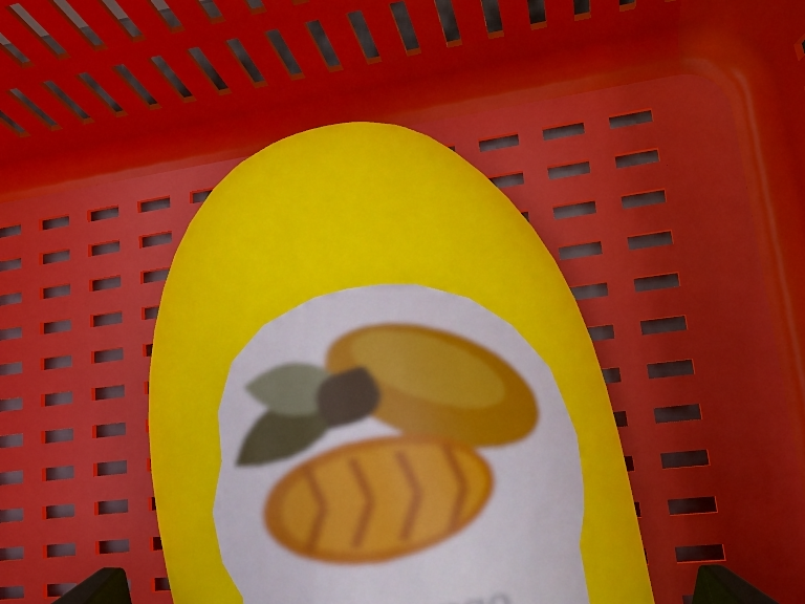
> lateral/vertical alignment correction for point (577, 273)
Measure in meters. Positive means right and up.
[+0.029, +0.031]
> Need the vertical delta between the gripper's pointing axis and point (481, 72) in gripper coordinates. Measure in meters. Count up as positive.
+0.063
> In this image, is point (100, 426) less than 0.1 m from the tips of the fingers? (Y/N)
Y.
